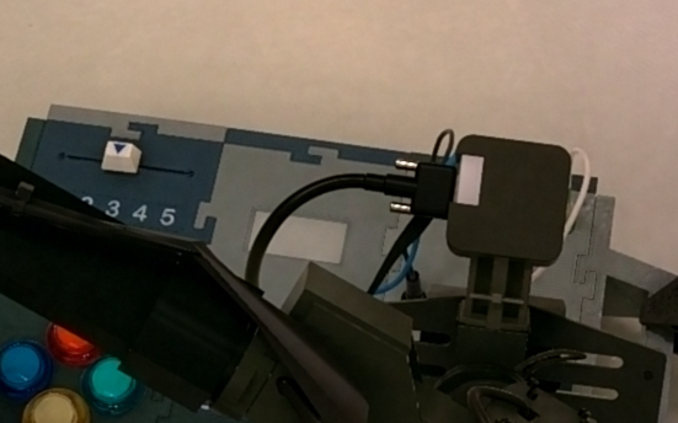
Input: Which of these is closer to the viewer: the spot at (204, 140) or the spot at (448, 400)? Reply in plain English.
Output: In the depth comparison of the spot at (204, 140) and the spot at (448, 400), the closer one is the spot at (448, 400).
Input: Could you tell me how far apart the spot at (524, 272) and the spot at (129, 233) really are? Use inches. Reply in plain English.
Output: distance from the spot at (524, 272) to the spot at (129, 233) is roughly 7.1 inches
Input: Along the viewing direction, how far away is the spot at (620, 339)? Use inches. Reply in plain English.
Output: The spot at (620, 339) is at a depth of 31.9 inches.
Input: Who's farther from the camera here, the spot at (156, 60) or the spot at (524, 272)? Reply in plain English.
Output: Of the spot at (156, 60) and the spot at (524, 272), the one farther from the camera is the spot at (156, 60).
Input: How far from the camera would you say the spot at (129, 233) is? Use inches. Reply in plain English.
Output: The spot at (129, 233) sits 26.5 inches from the camera.
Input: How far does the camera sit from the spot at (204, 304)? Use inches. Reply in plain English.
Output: By my estimate, the spot at (204, 304) is 27.1 inches from the camera.
